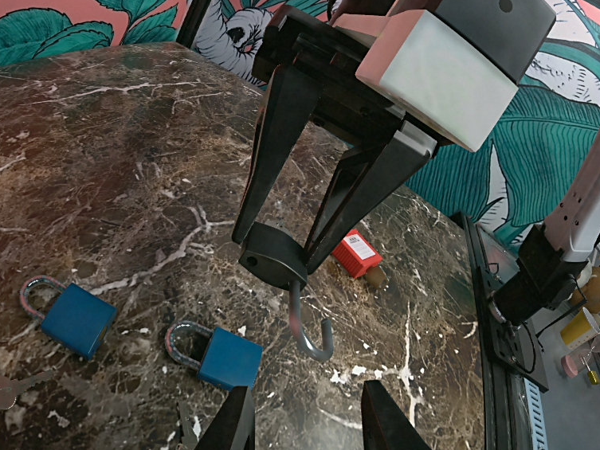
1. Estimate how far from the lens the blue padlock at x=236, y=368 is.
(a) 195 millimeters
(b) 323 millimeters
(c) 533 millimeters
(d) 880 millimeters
(a)
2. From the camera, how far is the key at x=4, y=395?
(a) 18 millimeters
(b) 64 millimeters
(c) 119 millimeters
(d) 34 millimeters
(c)
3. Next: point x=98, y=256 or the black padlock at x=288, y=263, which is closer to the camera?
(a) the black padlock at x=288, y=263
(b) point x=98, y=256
(a)
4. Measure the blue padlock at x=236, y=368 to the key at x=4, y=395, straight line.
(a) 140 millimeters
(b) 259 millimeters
(a)
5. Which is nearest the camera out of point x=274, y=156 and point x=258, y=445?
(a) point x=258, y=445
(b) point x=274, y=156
(b)
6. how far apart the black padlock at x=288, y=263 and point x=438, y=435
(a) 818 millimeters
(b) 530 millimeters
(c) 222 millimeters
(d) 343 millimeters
(c)
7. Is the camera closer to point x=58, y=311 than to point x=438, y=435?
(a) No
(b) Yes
(b)
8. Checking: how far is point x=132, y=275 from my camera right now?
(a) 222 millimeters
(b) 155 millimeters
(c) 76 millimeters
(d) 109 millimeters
(a)
